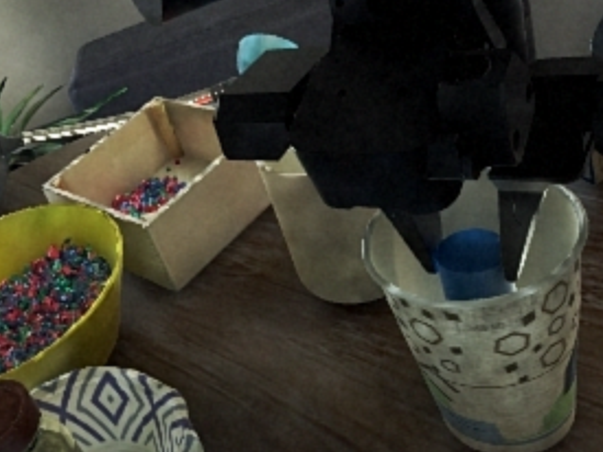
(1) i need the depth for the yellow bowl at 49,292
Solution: 553 mm.
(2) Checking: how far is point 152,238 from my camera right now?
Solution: 524 mm.
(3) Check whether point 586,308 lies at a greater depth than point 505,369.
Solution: Yes.
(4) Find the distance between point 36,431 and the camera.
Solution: 349 mm.
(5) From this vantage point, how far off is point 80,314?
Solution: 497 mm.
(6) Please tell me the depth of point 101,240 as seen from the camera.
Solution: 540 mm.
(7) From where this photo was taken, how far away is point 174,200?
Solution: 531 mm.
